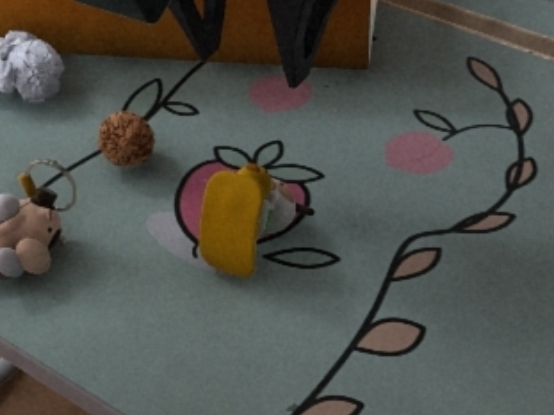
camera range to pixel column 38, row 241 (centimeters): 53
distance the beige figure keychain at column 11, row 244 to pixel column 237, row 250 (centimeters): 11
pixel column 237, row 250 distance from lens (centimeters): 52
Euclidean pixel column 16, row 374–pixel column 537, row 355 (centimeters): 47
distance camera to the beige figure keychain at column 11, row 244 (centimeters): 52
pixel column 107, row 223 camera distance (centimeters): 56
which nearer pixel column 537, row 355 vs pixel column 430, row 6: pixel column 537, row 355
